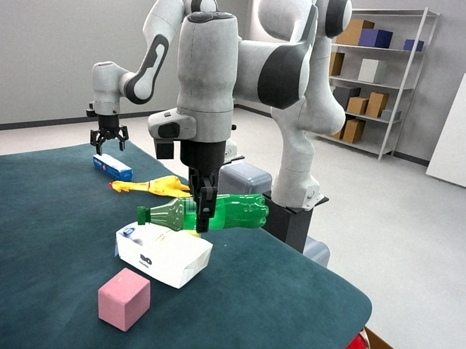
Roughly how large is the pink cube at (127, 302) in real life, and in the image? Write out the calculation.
True size ≈ 9.8 cm
Opposite edges: (107, 282), (141, 315)
Size in the image = sqrt((141 - 107)^2 + (315 - 282)^2) = 47 px
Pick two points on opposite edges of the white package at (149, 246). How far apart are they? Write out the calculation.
True size ≈ 22.2 cm
Opposite edges: (116, 233), (202, 268)
Size in the image = sqrt((202 - 116)^2 + (268 - 233)^2) = 93 px
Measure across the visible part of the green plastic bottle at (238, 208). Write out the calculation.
True size ≈ 6.0 cm
Opposite edges: (238, 195), (238, 227)
Size in the image = 227 - 195 = 32 px
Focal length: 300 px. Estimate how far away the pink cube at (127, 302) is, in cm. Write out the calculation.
Depth = focal length * true size / size in the image = 300 * 9.8 / 47 = 62.6 cm
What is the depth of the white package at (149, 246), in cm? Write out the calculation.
Depth = focal length * true size / size in the image = 300 * 22.2 / 93 = 71.6 cm
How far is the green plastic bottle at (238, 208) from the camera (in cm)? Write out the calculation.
Depth = focal length * true size / size in the image = 300 * 6.0 / 32 = 56.2 cm
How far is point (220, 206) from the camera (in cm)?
53.6
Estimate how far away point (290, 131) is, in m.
1.021
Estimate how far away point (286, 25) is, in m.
0.585
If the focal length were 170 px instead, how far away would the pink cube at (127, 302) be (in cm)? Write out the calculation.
Depth = focal length * true size / size in the image = 170 * 9.8 / 47 = 35.4 cm
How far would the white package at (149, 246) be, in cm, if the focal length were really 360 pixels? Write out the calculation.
Depth = focal length * true size / size in the image = 360 * 22.2 / 93 = 85.9 cm
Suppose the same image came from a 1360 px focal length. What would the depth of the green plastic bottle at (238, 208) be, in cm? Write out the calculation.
Depth = focal length * true size / size in the image = 1360 * 6.0 / 32 = 255.0 cm
